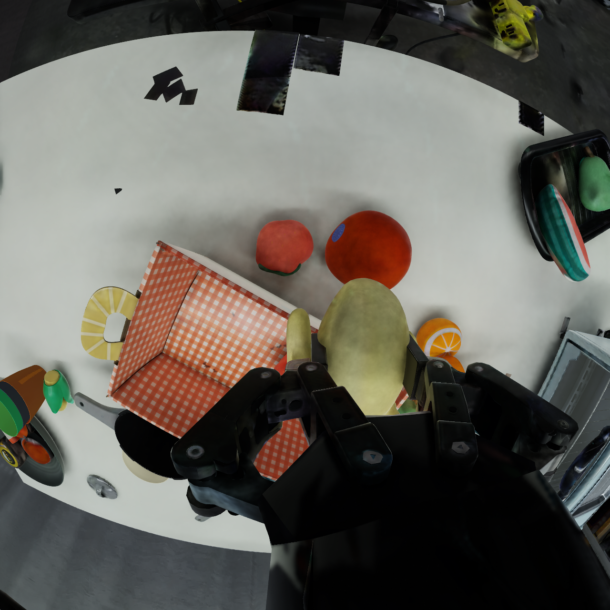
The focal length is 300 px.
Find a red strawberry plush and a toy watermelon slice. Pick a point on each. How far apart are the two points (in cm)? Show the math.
Red strawberry plush: at (276, 258), depth ≈ 28.1 cm
Toy watermelon slice: at (551, 222), depth ≈ 27.4 cm
Offset across the image ≈ 33.0 cm
Depth offset = 28.1 − 27.4 = 0.7 cm
Distance = √(offset across the image² + depth offset²) = √(33.0² + 0.7²) = 33.0 cm
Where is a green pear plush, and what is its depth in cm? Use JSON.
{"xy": [599, 200], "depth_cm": 26.7}
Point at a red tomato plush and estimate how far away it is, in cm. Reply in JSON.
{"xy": [385, 247], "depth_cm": 24.6}
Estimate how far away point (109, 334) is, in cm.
34.4
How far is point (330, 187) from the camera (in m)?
0.302
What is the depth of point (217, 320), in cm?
33.2
